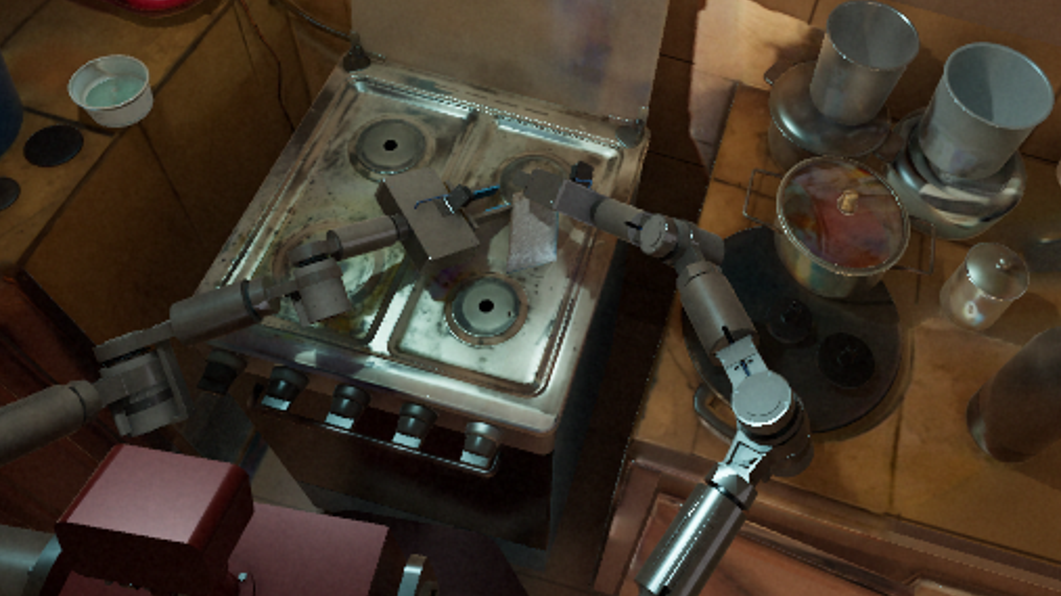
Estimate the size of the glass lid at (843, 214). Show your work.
Physical size ≈ 19.0 cm
Edge pixels: (796, 167), (891, 262)
Size in pixels = √((891 - 796)² + (262 - 167)²) = 134 px
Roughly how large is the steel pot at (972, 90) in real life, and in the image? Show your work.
Physical size ≈ 20.2 cm
Edge pixels: (931, 160), (1025, 56)
Size in pixels = √((1025 - 931)² + (160 - 56)²) = 140 px
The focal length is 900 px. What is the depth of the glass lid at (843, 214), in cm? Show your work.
Distance = focal length × physical size / size in pixels = 900 × 19.0 / 134 = 127.6 cm
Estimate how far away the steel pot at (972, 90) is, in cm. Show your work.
Distance = focal length × physical size / size in pixels = 900 × 20.2 / 140 = 129.9 cm
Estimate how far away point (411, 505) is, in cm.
172.2
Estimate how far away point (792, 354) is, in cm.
125.5
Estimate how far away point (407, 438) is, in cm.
121.3
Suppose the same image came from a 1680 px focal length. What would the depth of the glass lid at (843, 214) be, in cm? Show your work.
Distance = focal length × physical size / size in pixels = 1680 × 19.0 / 134 = 238.2 cm
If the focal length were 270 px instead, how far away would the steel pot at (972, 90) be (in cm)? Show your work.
Distance = focal length × physical size / size in pixels = 270 × 20.2 / 140 = 39.0 cm
